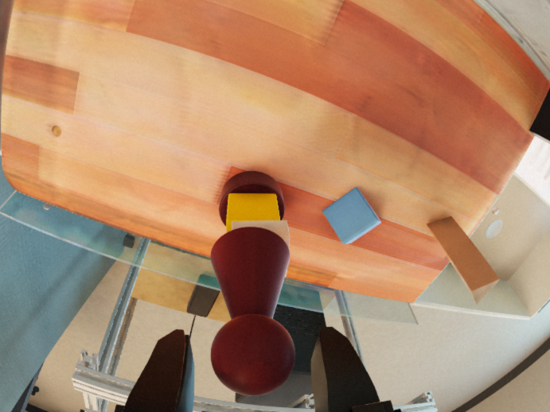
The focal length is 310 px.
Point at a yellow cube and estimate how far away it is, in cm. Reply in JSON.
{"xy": [252, 204], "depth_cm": 17.1}
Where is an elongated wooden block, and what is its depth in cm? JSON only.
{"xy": [463, 257], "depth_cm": 17.4}
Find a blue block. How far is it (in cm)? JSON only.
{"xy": [345, 215], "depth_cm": 19.9}
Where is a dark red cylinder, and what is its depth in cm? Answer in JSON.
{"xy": [250, 182], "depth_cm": 17.9}
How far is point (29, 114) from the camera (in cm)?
17.2
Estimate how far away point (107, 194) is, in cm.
20.4
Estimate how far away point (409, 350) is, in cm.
132.8
